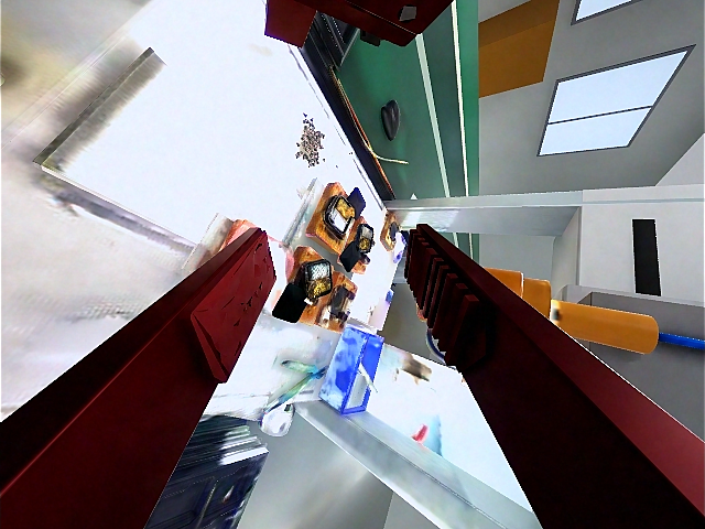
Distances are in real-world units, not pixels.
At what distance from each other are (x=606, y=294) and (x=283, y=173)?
35.8 cm

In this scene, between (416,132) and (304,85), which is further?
(416,132)

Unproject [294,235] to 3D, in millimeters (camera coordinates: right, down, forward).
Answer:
(-73, -37, 264)

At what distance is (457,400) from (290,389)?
1.159 ft

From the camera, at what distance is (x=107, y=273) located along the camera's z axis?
0.550 ft

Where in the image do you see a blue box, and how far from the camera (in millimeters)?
(356, 351), 417 millimeters

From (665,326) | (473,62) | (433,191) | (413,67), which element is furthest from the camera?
(473,62)

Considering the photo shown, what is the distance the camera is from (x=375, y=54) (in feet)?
1.306

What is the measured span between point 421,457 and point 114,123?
1.748ft

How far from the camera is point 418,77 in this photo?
21.81 inches

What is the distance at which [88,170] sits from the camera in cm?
13.9

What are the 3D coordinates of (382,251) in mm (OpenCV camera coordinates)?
(81, -34, 555)

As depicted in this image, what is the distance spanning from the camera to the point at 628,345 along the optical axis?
0.491 feet

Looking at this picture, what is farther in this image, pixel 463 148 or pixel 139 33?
pixel 463 148

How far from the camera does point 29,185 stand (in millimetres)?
135

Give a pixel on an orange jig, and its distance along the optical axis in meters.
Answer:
(307, 256), 0.257 meters

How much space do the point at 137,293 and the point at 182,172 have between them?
0.113 metres

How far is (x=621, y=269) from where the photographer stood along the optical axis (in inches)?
11.35

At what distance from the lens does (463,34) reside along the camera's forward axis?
79.2cm
